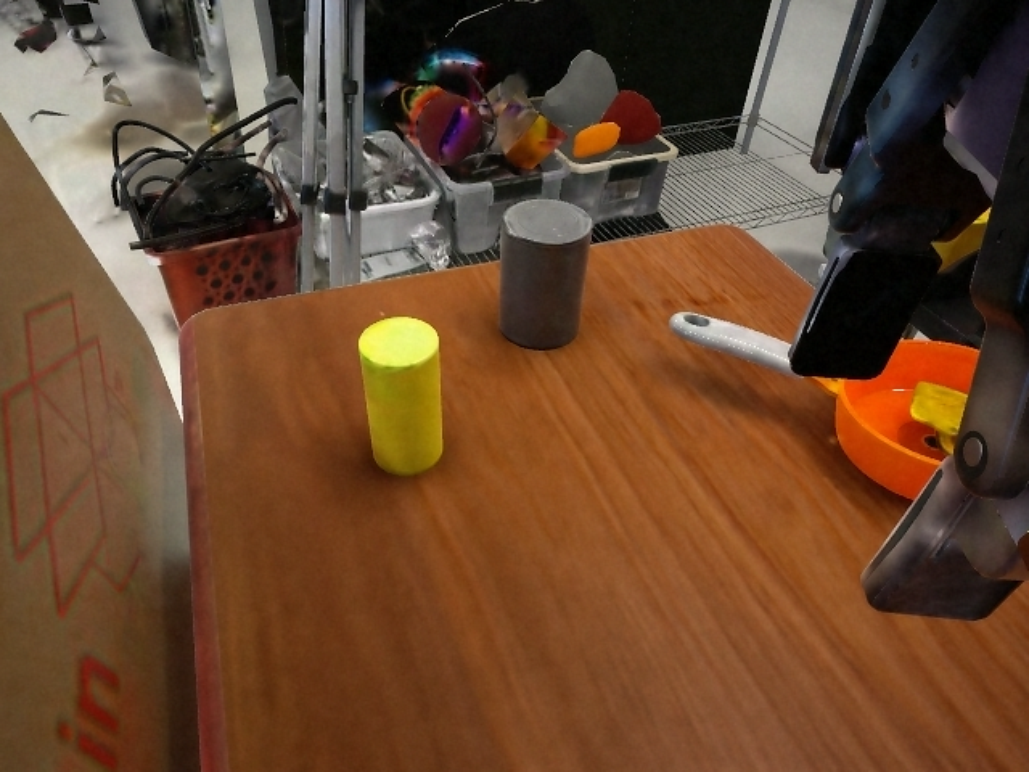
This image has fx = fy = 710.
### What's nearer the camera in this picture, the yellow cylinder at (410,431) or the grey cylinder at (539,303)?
The yellow cylinder.

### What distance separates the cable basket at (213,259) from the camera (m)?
Around 1.405 m.

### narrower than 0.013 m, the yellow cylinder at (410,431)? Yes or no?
No.

